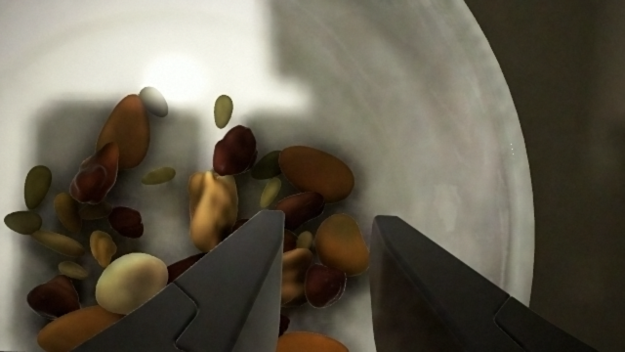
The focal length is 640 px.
Question: how much do i slide the jaws over and up or down so they're lined up on the almond at column 131, row 115
a) 0.050 metres to the left, 0.001 metres up
b) 0.050 metres to the right, 0.001 metres up
Answer: a) 0.050 metres to the left, 0.001 metres up

Question: side-to-side offset of the raisin at column 123, row 217 from fingertips
a) 0.052 metres to the left
b) 0.052 metres to the right
Answer: a) 0.052 metres to the left

Question: How far to the side of the end effector does the cranberry at column 98, row 180 lie?
a) 0.056 metres to the right
b) 0.056 metres to the left
Answer: b) 0.056 metres to the left

